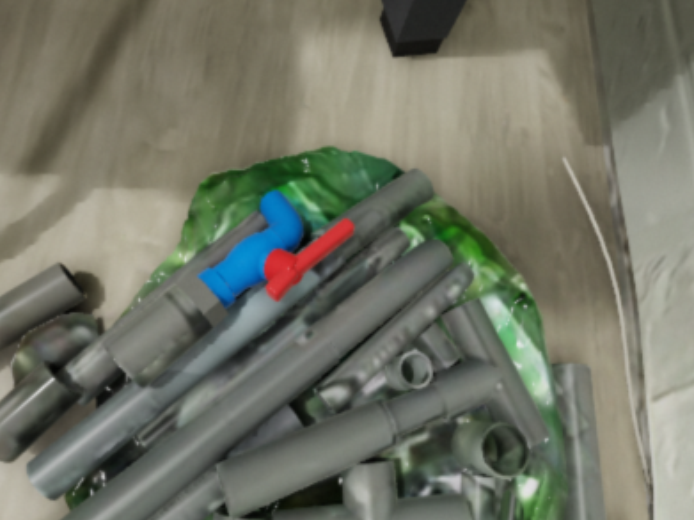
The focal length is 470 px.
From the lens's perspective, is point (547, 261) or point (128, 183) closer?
point (128, 183)

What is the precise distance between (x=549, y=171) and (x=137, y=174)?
29.7 centimetres

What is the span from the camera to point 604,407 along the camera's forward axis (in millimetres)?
312

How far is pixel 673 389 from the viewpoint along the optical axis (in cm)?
28.1

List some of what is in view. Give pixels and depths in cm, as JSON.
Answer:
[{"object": "tee fitting", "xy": [370, 512], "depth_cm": 23.7}, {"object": "green plastic bag", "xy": [540, 506], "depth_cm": 25.7}]

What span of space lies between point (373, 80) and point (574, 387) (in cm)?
25.3

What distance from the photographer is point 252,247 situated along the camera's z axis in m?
0.252

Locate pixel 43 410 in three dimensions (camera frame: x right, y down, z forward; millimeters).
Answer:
(-147, 72, 220)

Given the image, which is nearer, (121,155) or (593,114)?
(121,155)

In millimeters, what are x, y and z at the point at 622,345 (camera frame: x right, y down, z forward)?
(187, 58, 329)

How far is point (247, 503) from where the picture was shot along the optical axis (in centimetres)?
21.3

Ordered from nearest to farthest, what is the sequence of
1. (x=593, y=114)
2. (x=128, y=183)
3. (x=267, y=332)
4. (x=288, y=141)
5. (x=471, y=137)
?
(x=267, y=332), (x=128, y=183), (x=288, y=141), (x=471, y=137), (x=593, y=114)

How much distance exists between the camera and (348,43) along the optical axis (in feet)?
1.194

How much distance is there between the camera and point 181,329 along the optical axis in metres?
0.228

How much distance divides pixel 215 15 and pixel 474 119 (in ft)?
0.697

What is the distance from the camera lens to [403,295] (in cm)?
28.1

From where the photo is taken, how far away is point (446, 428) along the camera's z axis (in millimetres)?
285

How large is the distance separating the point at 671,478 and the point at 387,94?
30.4 centimetres
